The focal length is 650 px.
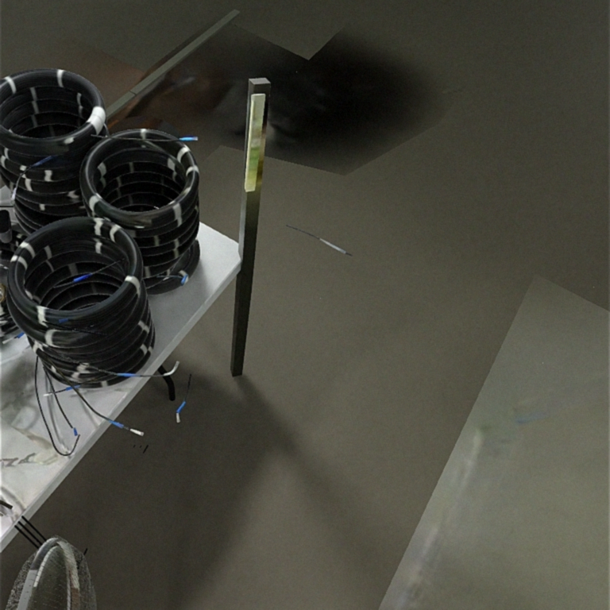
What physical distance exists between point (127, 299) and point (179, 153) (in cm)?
46.1

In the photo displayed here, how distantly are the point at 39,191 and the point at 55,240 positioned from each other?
21.9cm

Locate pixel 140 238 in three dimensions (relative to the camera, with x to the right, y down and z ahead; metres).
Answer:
(-0.421, -0.170, 1.674)

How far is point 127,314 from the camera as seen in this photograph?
60.24 inches

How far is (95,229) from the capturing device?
1.602m

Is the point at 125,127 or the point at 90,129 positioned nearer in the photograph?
the point at 90,129

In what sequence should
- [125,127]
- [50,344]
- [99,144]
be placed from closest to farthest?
[50,344] → [99,144] → [125,127]

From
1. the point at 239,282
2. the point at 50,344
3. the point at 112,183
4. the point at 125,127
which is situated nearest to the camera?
the point at 50,344

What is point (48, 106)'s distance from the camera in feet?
6.037

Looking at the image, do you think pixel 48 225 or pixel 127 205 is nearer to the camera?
pixel 48 225

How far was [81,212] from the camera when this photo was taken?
6.067ft

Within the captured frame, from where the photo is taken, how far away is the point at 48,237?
1.577 metres

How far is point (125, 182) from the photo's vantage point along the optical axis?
185.2 cm

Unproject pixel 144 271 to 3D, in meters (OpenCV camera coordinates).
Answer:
(-0.436, -0.092, 1.777)

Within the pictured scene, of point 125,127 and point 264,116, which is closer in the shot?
point 264,116

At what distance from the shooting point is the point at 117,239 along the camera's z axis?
1.587m

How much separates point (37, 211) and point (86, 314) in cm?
55.8

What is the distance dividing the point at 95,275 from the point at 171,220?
277 millimetres

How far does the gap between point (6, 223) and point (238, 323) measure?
843mm

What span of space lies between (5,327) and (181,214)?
567mm

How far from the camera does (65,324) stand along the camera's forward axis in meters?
1.450

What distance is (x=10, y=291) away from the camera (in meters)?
1.473

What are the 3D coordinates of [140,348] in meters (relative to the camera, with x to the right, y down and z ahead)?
(-0.427, 0.112, 1.689)
